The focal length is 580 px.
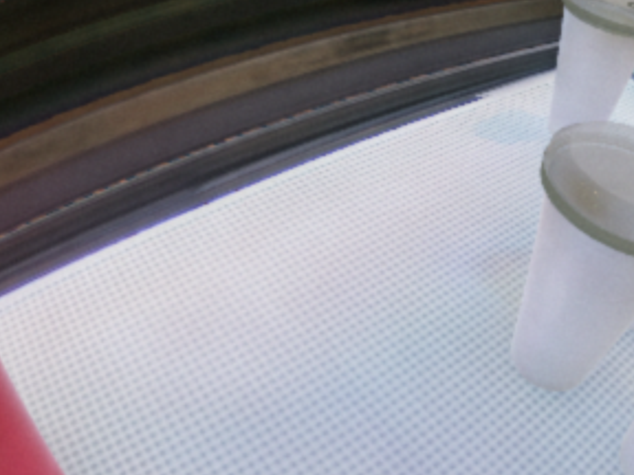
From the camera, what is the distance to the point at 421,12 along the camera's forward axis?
497 millimetres

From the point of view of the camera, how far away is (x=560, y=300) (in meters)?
0.277

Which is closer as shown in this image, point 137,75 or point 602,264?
point 602,264

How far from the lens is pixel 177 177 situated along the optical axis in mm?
436

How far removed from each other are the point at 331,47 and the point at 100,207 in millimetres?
220

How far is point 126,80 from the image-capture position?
1.316 ft

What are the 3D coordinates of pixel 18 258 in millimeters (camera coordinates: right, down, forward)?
(-218, 11, 386)

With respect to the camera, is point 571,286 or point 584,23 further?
point 584,23

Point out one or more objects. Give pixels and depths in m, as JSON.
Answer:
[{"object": "white cup", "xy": [597, 205], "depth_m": 0.227}]

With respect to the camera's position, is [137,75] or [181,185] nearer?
[137,75]

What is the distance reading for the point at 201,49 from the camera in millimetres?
438

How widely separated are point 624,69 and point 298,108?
287 millimetres

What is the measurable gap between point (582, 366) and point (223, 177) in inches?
11.97

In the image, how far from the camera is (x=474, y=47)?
55.0 centimetres

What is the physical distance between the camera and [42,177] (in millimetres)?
367

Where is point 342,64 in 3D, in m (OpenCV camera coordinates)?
(0.021, -0.145, 0.470)

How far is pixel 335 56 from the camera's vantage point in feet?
1.514

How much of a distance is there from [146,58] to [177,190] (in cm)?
11.0
